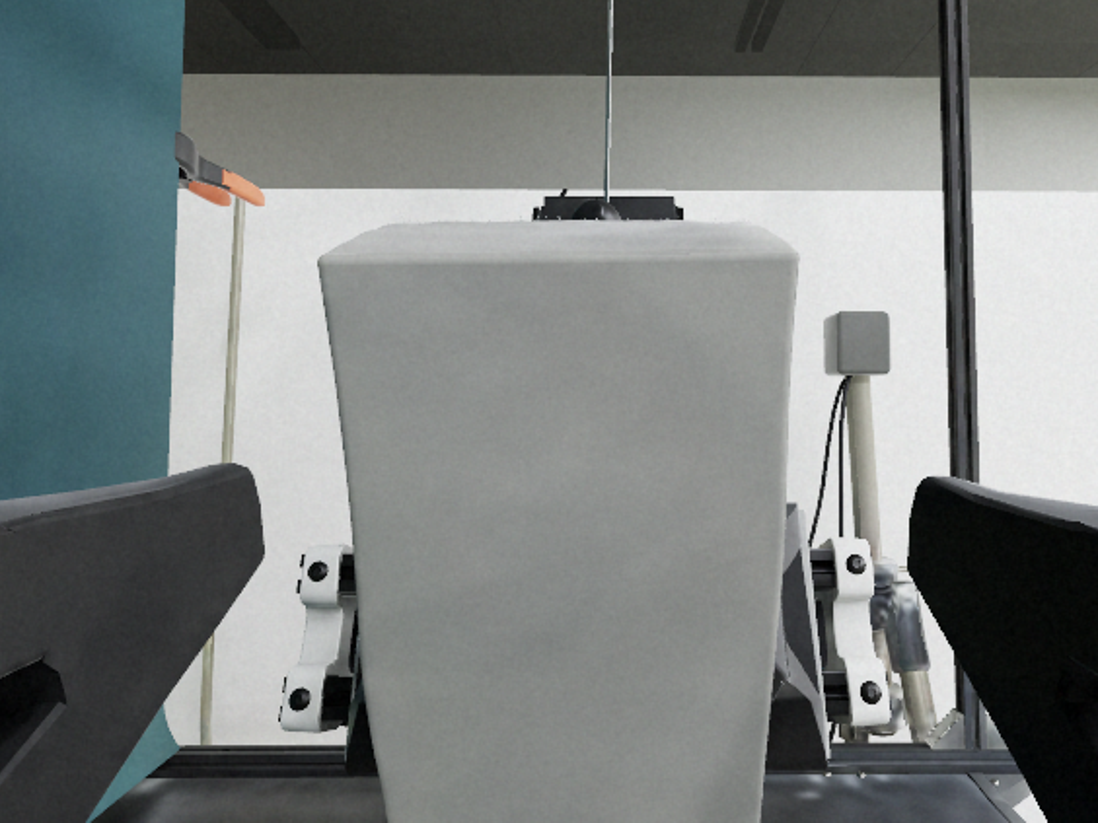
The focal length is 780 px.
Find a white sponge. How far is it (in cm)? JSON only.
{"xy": [581, 590], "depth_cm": 10.6}
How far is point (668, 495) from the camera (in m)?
0.10
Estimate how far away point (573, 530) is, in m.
0.10
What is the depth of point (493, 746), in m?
0.11
